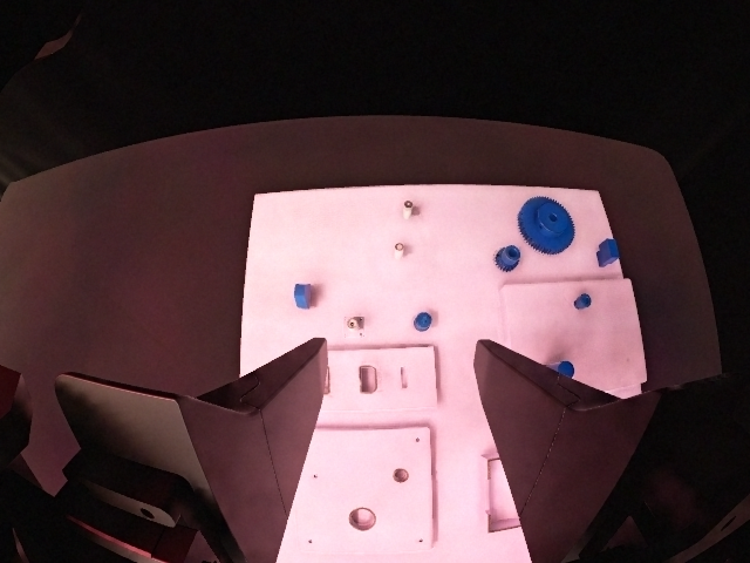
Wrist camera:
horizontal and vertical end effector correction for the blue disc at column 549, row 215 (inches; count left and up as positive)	[-6.1, +1.1]
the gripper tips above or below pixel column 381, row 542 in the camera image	above
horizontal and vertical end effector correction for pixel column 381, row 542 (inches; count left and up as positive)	[+0.2, -8.4]
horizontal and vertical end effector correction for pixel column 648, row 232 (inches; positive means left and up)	[-12.5, +0.6]
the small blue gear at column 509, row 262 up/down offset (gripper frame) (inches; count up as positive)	-0.5
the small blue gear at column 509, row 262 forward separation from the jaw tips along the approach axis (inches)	7.3
